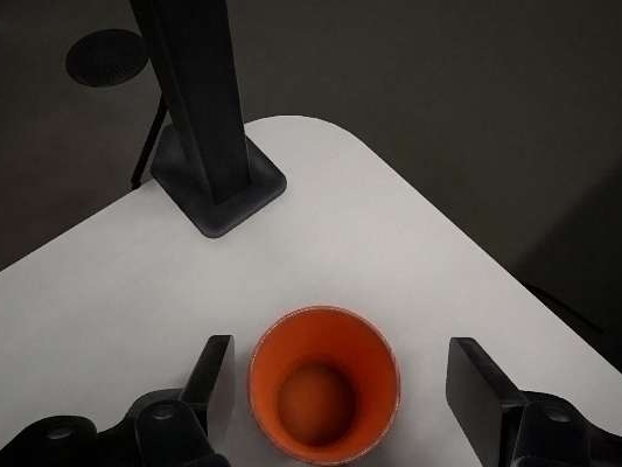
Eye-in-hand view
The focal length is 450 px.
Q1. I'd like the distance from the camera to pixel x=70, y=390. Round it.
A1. Roughly 17 cm.

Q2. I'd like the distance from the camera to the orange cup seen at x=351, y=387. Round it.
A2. Roughly 17 cm.

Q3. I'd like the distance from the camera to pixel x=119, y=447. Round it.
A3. Roughly 9 cm.

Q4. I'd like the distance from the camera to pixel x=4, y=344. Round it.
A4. Roughly 17 cm.

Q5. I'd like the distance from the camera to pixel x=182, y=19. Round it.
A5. Roughly 12 cm.

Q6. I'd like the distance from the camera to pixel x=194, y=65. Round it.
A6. Roughly 13 cm.

